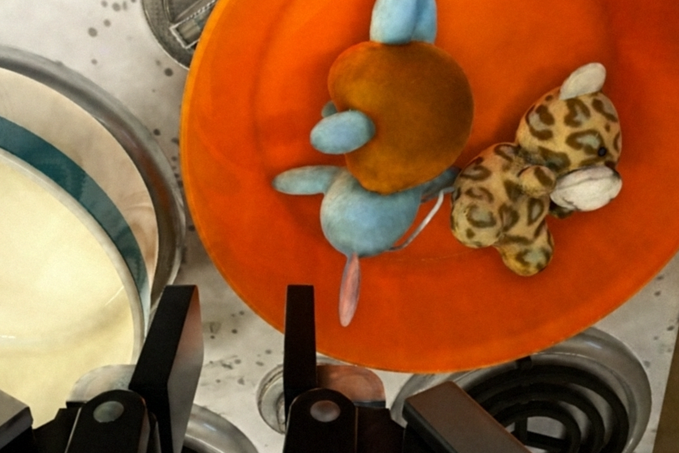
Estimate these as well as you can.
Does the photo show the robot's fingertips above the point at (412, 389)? yes
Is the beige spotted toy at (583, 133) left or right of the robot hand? right
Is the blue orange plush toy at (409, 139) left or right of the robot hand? right
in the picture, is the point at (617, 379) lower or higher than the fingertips lower
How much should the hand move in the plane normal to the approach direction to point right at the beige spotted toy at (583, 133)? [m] right: 0.097, up: 0.022
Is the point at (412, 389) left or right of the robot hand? right
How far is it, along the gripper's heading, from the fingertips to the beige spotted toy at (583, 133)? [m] 0.061
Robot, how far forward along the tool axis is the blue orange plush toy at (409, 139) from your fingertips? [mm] 45
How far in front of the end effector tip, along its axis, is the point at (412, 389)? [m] 0.112
